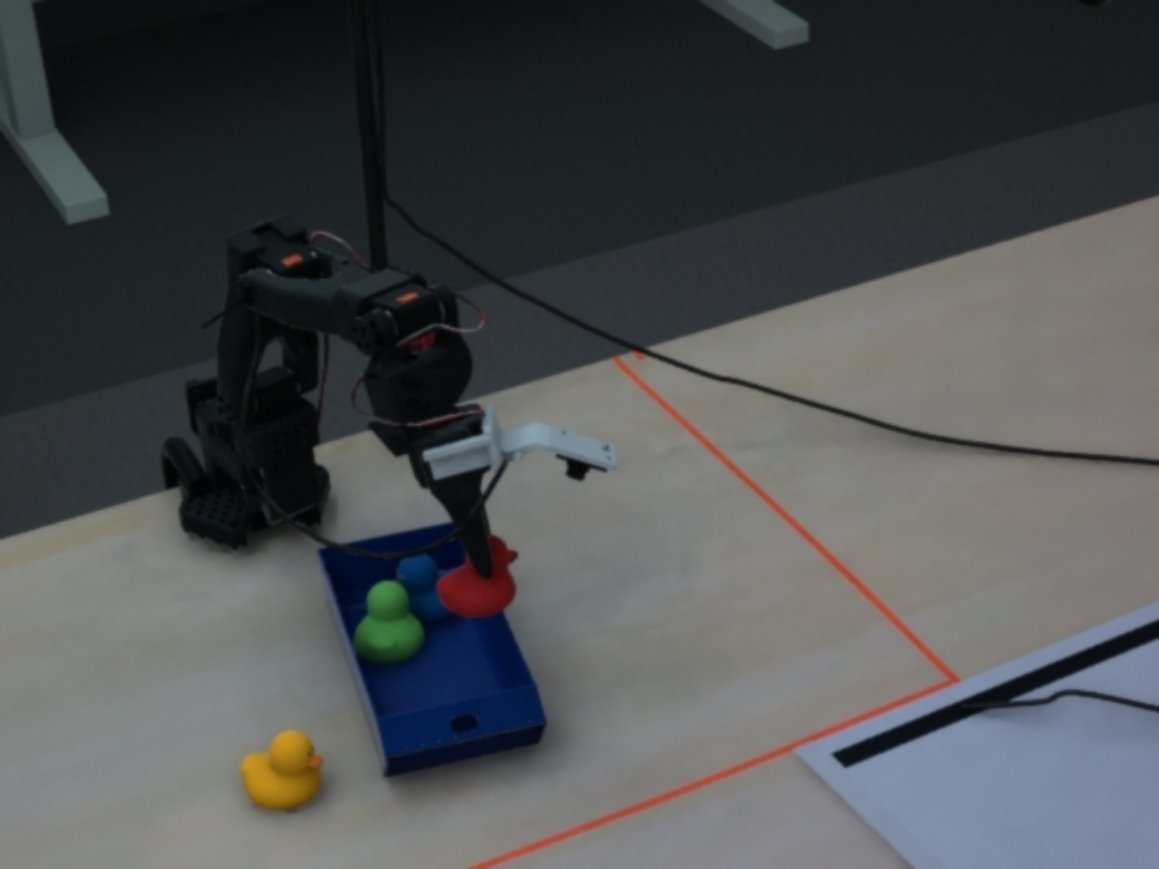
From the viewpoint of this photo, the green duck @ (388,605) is 5.1 feet away.
